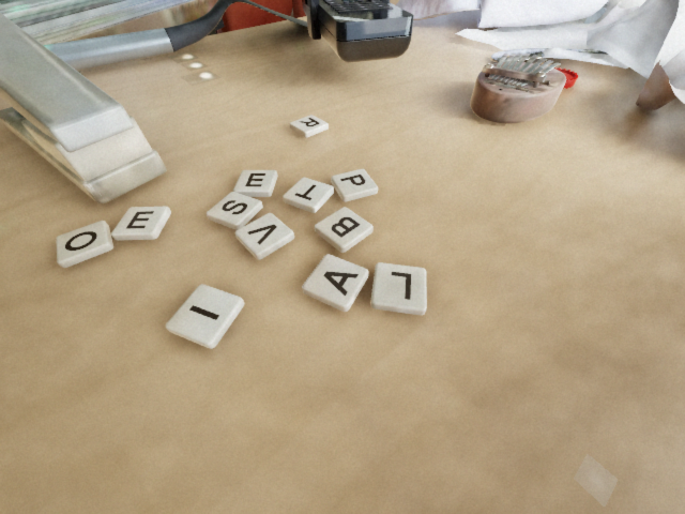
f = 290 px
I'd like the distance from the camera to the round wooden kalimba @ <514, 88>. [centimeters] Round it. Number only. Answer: 18
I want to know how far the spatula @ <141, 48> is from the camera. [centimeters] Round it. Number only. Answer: 28
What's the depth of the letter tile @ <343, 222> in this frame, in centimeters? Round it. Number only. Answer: 13
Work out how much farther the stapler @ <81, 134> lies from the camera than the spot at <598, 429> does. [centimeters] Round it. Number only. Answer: 5
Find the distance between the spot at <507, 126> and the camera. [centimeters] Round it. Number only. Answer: 19
